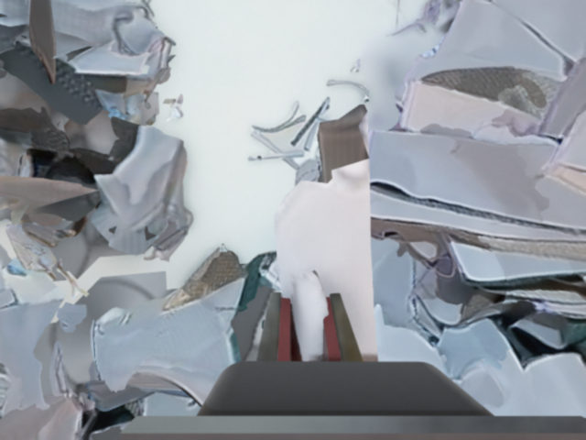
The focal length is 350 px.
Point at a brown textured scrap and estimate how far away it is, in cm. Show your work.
Location: (221, 275)
Edges: (186, 279), (238, 258)
Apparent size = sqrt((238 - 186)^2 + (279 - 258)^2) = 56 px
Physical size ≈ 5.8 cm
Depth = focal length * physical size / apparent size = 350 * 5.8 / 56 = 36.2 cm
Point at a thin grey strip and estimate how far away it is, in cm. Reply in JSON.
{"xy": [298, 115], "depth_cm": 40.0}
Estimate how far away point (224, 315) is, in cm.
35.7
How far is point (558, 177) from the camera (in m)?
0.286
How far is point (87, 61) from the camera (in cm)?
25.9
